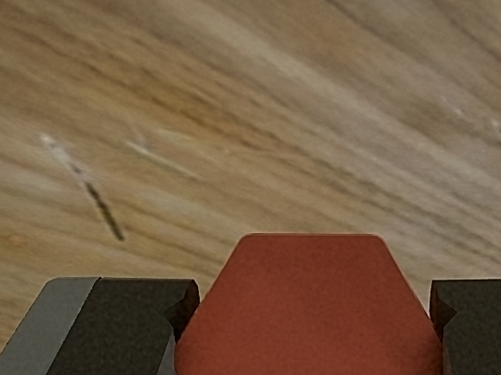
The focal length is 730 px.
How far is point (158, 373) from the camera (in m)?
0.063
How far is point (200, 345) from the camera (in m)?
0.068
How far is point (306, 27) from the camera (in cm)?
14.8
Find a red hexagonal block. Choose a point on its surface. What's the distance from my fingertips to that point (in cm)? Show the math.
Where the fingertips would meet: pixel (316, 321), depth ≈ 8.2 cm
Red hexagonal block: pixel (269, 339), depth ≈ 6.8 cm
Ahead = object depth − fingertip depth = 6.8 − 8.2 = -1.4 cm
Right of the fingertips ≈ -0.4 cm
Down from the fingertips ≈ -0.1 cm
Total distance = √(ahead² + right² + down²) = √((-1.4)² + (-0.4)² + (-0.1)²) = 1.5 cm
